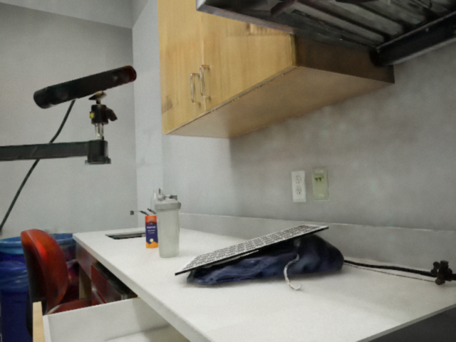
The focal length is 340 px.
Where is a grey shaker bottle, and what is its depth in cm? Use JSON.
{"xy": [170, 208], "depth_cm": 117.3}
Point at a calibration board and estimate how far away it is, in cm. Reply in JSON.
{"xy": [223, 257], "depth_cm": 81.6}
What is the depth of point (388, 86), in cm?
93.7
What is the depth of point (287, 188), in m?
1.312
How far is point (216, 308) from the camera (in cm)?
63.2
